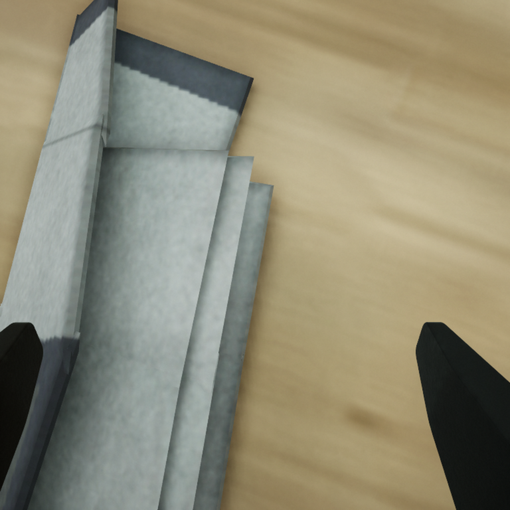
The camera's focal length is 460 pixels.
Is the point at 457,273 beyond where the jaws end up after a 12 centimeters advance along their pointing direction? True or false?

false

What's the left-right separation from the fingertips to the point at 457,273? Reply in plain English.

The side-to-side move that centers the gripper on the point at 457,273 is 9.1 centimeters to the right.

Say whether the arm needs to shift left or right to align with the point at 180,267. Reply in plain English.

To center on the point at 180,267, the arm must translate left.

